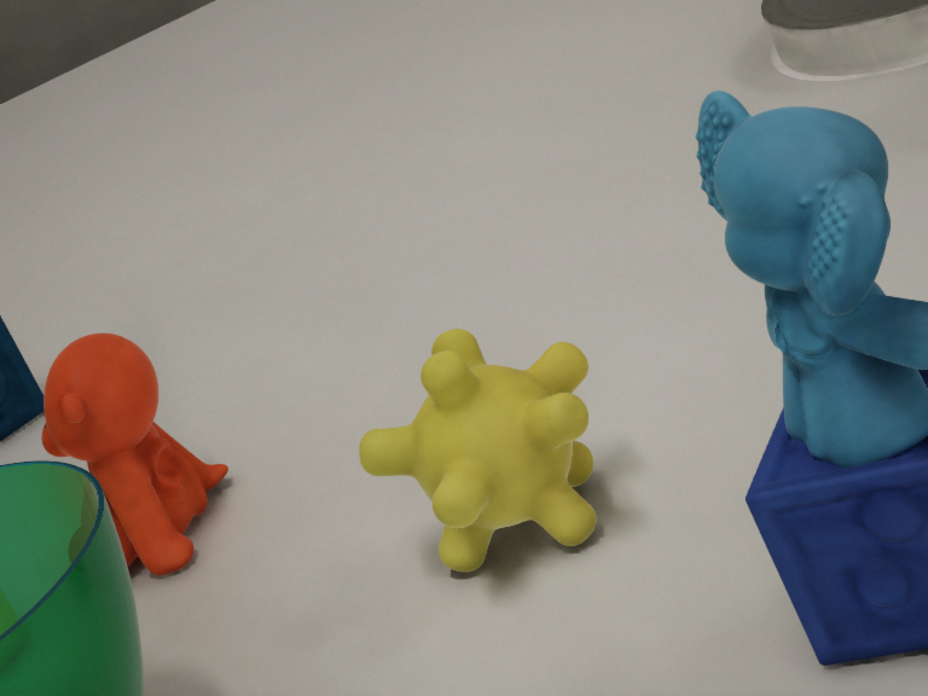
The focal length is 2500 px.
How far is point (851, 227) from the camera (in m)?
0.566
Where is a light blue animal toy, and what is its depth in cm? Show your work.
Pixel: (776, 193)
Opposite edges: (776, 108), (874, 461)
Size in pixels = sqrt((874 - 776)^2 + (461 - 108)^2) = 366 px
Physical size: about 8.8 cm
Distance from the camera = focal length * physical size / size in pixels = 2500 * 8.8 / 366 = 60.1 cm
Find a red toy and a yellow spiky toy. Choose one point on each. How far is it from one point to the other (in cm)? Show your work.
Red toy: pixel (105, 423), depth: about 84.1 cm
Yellow spiky toy: pixel (473, 464), depth: about 73.2 cm
Gap in the image plane: about 12.3 cm
Depth gap = 84.1 - 73.2 = 10.9 cm
Total distance = sqrt(gap in the image plane^2 + depth gap^2) = sqrt(12.3^2 + 10.9^2) = 16.4 cm
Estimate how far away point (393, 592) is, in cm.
77.2
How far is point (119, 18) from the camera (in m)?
1.605
